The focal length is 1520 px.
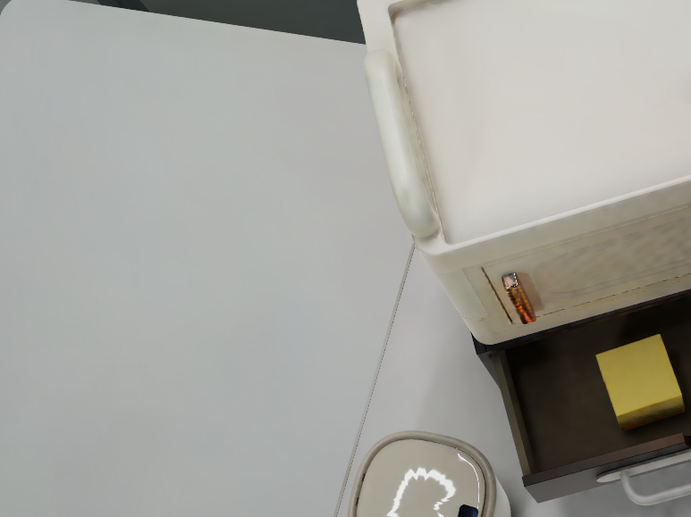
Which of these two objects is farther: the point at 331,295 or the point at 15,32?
the point at 15,32

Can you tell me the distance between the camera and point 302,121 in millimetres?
1715

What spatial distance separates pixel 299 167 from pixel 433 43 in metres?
0.50

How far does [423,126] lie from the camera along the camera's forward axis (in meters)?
1.19

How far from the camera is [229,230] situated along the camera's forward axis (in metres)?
1.69

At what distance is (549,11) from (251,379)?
60.1 centimetres

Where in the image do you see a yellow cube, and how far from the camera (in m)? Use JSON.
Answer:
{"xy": [633, 366], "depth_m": 1.334}

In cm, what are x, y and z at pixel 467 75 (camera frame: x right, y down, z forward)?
(9.6, -14.5, 119.7)

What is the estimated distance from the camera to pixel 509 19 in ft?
3.95

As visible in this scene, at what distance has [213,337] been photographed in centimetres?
165.7

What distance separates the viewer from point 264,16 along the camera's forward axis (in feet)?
7.71

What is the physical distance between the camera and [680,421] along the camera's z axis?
1371 mm

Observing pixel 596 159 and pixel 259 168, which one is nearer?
pixel 596 159

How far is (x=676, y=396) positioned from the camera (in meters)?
1.32

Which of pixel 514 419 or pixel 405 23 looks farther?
pixel 514 419

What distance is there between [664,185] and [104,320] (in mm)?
793

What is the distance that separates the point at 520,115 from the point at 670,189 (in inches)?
5.47

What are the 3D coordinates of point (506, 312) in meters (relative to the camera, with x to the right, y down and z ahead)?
(0.136, 0.046, 1.282)

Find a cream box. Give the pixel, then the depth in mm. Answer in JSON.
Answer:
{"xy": [577, 93], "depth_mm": 1168}
